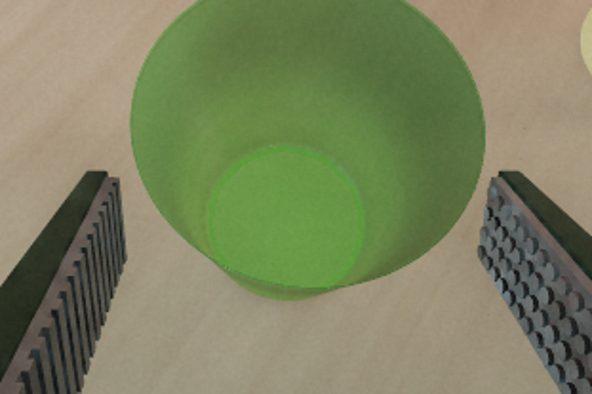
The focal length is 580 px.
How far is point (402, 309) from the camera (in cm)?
19.0
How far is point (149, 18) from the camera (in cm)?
24.0
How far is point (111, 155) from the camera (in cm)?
21.3
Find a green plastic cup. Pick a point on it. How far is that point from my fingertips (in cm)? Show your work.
Where the fingertips would meet: pixel (298, 192), depth ≈ 14.7 cm
Green plastic cup: pixel (353, 126), depth ≈ 18.9 cm
Forward = object depth - fingertip depth = 18.9 - 14.7 = 4.2 cm
Right of the fingertips ≈ 2.1 cm
Down from the fingertips ≈ -1.7 cm
Distance = sqrt(forward^2 + right^2 + down^2) = sqrt(4.2^2 + 2.1^2 + (-1.7)^2) = 5.0 cm
